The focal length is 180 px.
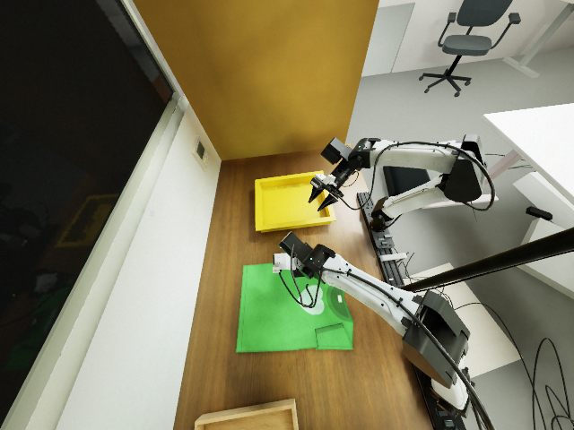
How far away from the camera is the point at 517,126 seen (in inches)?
37.39

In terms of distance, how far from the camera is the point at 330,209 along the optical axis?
2.606 ft

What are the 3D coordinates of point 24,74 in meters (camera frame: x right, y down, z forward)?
(-0.490, -0.262, 0.332)

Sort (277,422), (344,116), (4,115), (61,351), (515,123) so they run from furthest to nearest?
(515,123)
(344,116)
(277,422)
(61,351)
(4,115)

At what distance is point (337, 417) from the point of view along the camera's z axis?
51.2cm

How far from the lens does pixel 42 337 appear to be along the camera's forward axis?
1.057 feet

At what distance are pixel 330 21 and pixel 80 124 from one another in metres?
0.793

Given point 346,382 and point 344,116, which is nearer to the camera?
point 346,382

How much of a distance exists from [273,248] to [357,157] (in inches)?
19.41

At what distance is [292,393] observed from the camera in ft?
1.787

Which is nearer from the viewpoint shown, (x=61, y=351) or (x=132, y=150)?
(x=61, y=351)

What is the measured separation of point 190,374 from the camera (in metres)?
0.591

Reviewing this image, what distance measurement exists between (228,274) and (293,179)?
0.545m

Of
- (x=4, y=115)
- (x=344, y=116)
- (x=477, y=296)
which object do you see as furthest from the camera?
(x=477, y=296)

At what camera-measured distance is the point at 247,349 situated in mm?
606

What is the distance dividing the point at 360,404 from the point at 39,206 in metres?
0.909

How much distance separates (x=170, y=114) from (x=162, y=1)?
0.319 meters

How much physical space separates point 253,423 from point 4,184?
788mm

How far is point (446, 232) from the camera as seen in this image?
1500 mm

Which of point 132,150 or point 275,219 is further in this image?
point 275,219

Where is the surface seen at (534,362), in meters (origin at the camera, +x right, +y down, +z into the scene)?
(1.475, 0.881, 1.060)

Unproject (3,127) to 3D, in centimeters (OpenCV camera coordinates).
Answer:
(-48.0, -14.8, 30.0)

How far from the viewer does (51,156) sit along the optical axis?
358mm
